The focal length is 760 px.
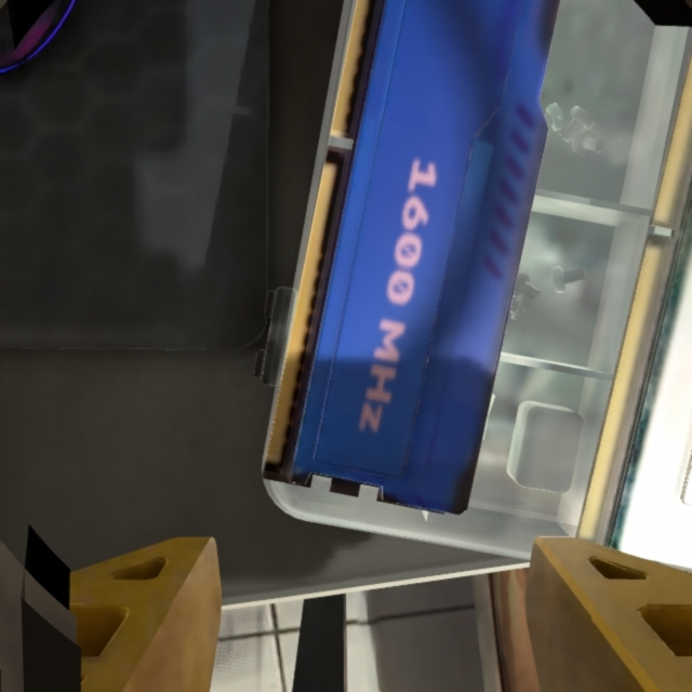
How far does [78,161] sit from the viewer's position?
0.171 metres

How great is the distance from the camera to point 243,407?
0.177 meters

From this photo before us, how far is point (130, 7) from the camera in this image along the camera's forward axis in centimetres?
16.9

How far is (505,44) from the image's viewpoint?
0.116m

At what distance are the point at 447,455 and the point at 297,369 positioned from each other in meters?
0.027

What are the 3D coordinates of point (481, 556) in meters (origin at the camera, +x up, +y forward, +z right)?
(-0.049, 0.179, 0.032)

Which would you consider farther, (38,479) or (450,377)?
(38,479)

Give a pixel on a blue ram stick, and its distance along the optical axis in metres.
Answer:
[434, 117], 0.117 metres

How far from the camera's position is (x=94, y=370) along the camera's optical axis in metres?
0.176

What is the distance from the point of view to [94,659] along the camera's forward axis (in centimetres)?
7.0

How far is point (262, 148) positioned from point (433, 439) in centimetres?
8.5

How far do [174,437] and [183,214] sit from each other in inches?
2.02

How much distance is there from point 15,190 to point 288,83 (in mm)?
66

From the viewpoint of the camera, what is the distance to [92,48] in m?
0.170

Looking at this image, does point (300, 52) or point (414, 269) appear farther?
point (300, 52)

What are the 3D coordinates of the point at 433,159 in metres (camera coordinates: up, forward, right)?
(0.029, 0.117, 0.013)

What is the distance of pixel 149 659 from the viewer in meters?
0.072

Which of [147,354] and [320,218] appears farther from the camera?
[147,354]
